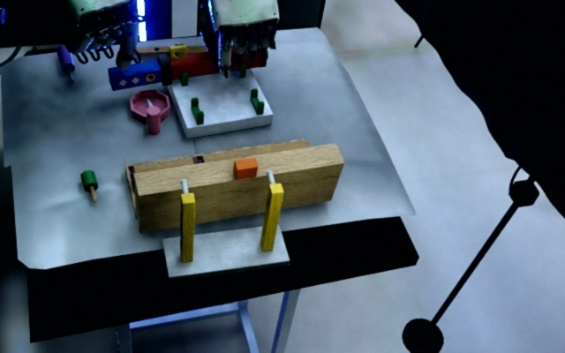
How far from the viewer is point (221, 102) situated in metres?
1.015

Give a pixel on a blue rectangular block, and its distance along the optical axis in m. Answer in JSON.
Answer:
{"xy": [136, 78], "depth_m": 0.991}

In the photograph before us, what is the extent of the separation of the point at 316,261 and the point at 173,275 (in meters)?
0.182

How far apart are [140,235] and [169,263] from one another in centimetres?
6.5

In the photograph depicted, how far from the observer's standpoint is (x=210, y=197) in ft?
2.744

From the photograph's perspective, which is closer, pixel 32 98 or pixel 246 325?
pixel 32 98

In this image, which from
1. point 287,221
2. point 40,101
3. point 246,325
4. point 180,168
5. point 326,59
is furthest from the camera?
point 246,325

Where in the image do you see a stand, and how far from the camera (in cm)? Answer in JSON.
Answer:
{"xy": [207, 251], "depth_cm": 85.0}

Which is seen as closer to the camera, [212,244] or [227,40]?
[212,244]

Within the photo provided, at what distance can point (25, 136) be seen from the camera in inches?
37.71

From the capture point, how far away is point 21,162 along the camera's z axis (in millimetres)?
927

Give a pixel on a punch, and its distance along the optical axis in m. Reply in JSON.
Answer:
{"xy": [69, 68], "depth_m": 1.043}

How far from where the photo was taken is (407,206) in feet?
3.155

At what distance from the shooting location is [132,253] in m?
0.854

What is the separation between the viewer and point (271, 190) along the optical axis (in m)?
0.776

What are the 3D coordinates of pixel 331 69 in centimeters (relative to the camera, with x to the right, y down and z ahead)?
(8.0, -17.6, 113.4)

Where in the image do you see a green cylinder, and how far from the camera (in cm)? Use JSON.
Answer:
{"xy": [87, 178], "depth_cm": 89.7}

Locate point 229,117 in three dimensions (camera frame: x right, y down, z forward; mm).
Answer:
(-76, -85, 996)

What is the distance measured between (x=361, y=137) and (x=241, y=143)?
18.2 centimetres

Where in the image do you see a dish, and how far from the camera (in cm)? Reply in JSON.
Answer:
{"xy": [145, 115], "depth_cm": 98.9}

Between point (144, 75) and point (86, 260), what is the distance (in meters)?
0.293

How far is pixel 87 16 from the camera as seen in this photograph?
858mm
